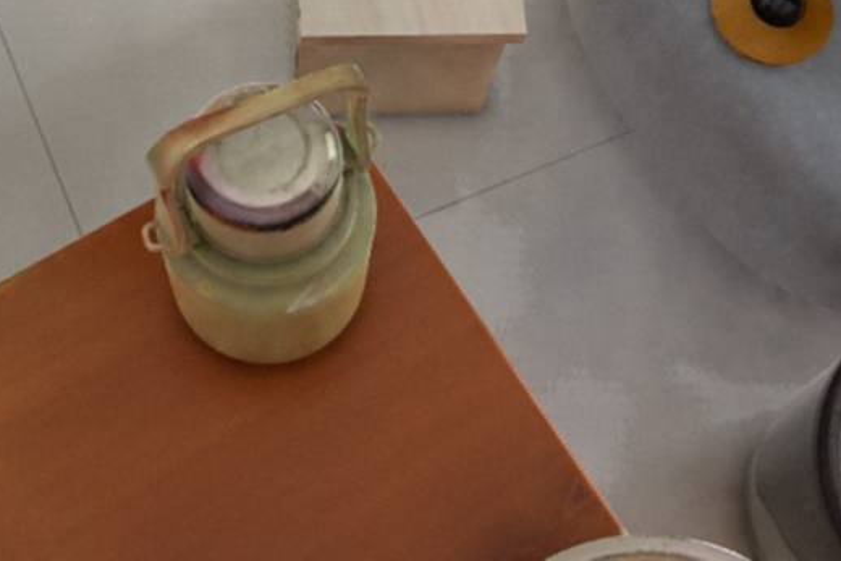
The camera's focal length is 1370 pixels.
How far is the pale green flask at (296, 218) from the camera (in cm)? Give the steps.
True size ≈ 10.3 cm
Endpoints: (166, 268), (373, 190)
Size in the image = √((373 − 166)² + (268 − 190)²) = 221 px
Distance = focal length × true size / size in the image = 1370 × 10.3 / 221 = 63.9 cm
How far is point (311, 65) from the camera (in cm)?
116.5
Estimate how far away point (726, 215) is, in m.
1.140
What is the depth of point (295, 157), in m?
0.573
